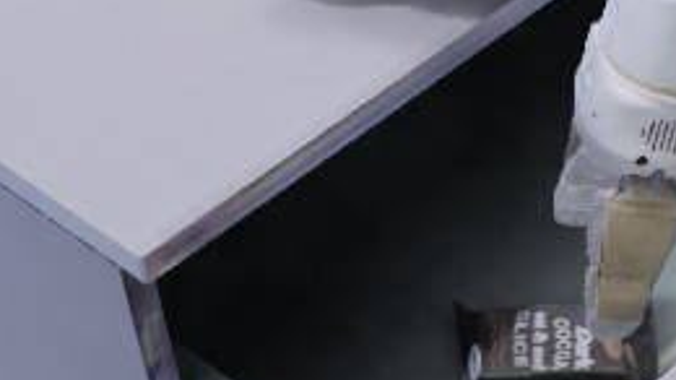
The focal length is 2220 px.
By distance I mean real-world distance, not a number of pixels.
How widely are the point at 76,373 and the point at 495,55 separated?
456mm

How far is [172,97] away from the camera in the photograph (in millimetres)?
1217

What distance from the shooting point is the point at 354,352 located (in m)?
1.39

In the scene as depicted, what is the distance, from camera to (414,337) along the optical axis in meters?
1.39

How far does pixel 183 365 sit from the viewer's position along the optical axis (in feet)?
4.12

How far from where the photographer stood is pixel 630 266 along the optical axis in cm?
123.3

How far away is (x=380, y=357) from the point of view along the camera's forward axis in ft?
4.53

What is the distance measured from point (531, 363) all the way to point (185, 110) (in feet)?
0.93

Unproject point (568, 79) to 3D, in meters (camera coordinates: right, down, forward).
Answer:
(0.163, -0.078, 1.563)

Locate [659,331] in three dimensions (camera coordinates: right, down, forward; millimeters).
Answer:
(199, 88, 1367)

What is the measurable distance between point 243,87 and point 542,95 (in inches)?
15.31

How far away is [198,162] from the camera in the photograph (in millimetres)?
1173

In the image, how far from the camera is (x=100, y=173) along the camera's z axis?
46.33 inches

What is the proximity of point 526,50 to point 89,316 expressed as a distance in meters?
0.50

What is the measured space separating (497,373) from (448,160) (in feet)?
0.72

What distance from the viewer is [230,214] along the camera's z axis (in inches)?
45.52

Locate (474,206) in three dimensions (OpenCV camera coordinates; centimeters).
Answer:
(9.1, 1.1, 147.4)
